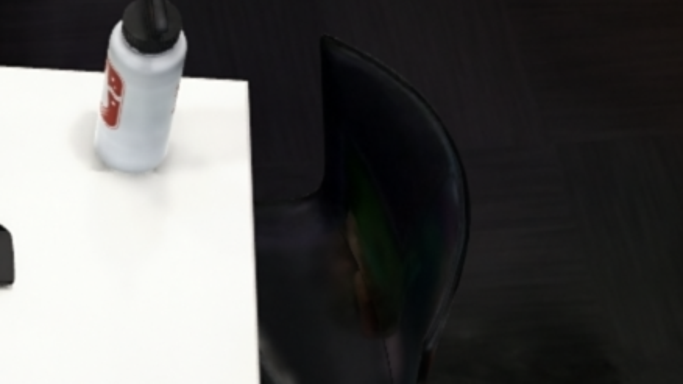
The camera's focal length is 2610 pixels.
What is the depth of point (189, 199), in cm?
317.2
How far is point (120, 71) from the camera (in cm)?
304.6
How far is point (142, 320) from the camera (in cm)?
306.5
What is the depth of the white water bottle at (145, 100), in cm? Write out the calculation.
Physical span ~ 9.0 cm
Endpoints: (101, 93), (176, 105)
Apparent span = sqrt((176 - 101)**2 + (105 - 93)**2) = 76 px
Distance from the camera = focal length * physical span / apparent span = 2610 * 9.0 / 76 = 309.1 cm
